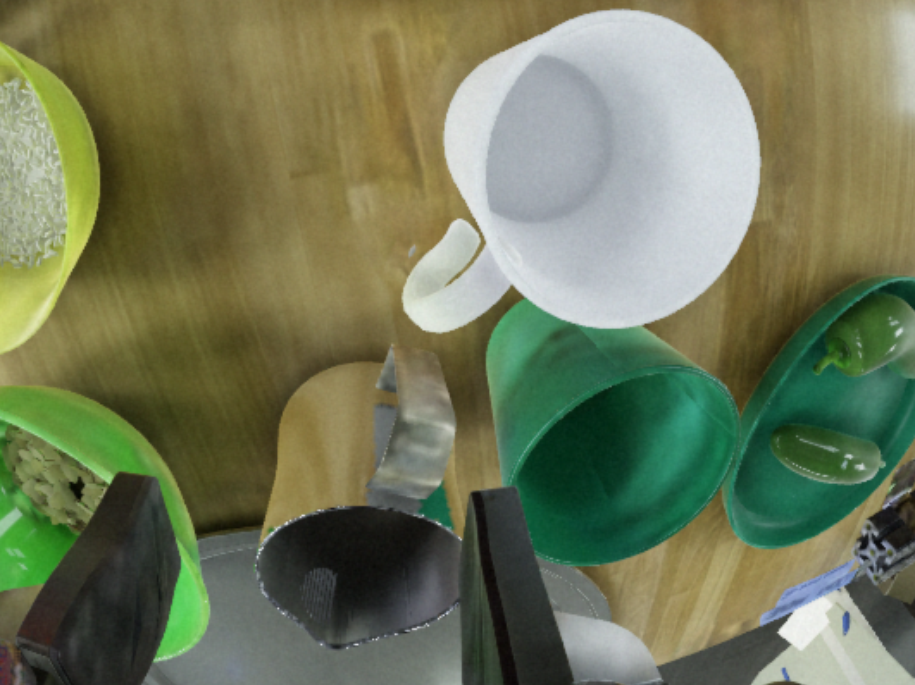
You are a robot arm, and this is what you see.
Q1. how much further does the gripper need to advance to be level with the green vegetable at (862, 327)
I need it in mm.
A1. It's 99 millimeters.

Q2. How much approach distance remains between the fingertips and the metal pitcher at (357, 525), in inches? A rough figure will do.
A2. Approx. 4 inches.

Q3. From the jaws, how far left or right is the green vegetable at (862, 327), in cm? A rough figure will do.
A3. Something like 23 centimeters to the right.

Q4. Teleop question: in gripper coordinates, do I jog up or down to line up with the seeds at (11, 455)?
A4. In the gripper frame, the vertical direction toward the seeds at (11, 455) is down.

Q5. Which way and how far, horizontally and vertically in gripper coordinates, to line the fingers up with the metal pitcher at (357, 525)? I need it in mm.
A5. The gripper should go 1 millimeter to the right and 96 millimeters down.

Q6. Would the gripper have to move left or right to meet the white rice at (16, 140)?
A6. From what I can see, left.

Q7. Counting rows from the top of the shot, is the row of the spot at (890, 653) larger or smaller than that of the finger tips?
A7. The row number is larger for the spot at (890, 653).

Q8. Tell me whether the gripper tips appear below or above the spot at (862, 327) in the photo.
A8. In the photo, the gripper tips are below the spot at (862, 327).

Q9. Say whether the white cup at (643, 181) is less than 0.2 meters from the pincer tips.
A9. yes

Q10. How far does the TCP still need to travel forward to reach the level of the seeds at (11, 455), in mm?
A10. Close to 112 millimeters.

